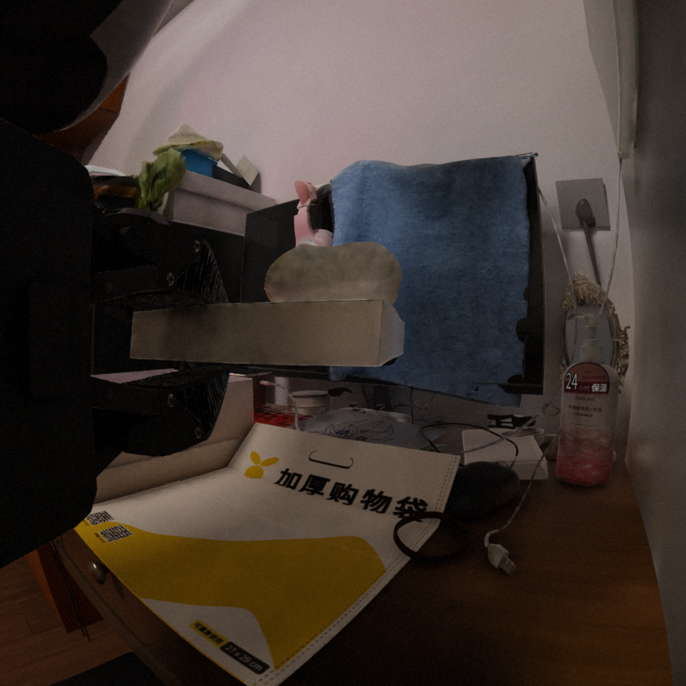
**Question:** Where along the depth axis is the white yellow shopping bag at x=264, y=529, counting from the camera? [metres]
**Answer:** 0.301 m

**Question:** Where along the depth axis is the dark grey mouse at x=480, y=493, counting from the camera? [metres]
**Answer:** 0.319 m

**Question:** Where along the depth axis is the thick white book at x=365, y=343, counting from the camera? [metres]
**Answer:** 0.147 m

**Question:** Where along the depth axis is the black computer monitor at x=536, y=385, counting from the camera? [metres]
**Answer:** 0.474 m

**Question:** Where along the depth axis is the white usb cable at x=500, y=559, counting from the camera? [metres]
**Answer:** 0.231 m

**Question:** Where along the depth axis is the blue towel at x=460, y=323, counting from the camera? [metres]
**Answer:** 0.532 m

